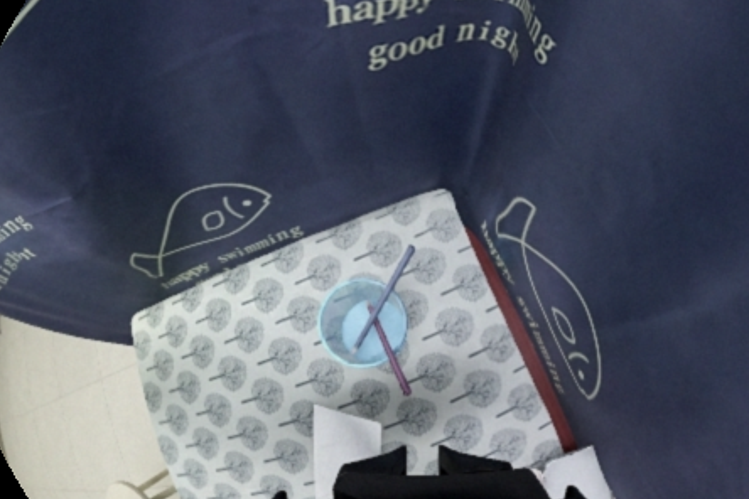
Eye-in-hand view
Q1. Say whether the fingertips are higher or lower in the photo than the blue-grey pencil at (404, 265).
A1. Lower.

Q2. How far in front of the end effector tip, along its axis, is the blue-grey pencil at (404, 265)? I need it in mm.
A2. 111 millimetres.

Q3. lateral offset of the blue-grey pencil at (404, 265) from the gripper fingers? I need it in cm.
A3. Left: 1.4 centimetres.

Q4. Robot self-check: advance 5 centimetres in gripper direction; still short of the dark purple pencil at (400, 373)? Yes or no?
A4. Yes.

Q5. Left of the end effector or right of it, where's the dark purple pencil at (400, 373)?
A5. Left.

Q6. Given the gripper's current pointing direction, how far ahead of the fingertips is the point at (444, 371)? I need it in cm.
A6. 21.9 centimetres.

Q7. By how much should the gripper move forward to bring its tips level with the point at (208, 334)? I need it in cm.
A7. 22.5 centimetres.

